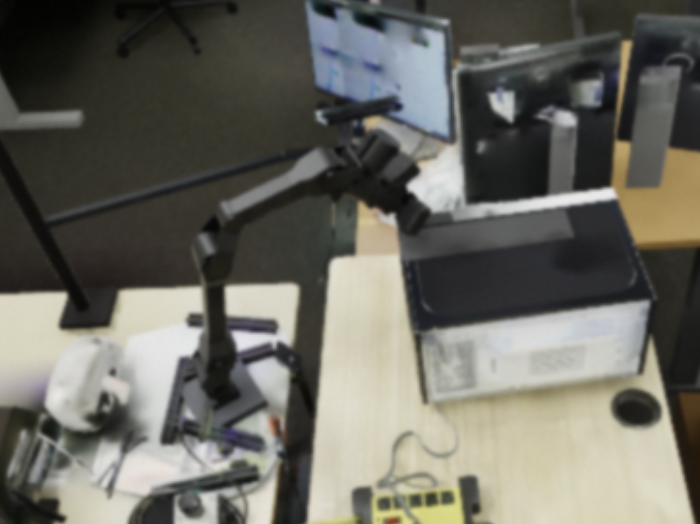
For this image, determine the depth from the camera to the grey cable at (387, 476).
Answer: 1.47 m
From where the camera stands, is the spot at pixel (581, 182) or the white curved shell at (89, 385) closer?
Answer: the white curved shell at (89, 385)
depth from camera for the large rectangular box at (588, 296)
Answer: 1.56 m
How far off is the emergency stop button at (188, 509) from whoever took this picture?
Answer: 1.53 m
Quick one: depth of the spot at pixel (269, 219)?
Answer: 3.40 m
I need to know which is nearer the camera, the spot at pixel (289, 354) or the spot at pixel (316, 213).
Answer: the spot at pixel (289, 354)
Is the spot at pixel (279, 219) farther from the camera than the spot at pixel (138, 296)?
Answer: yes
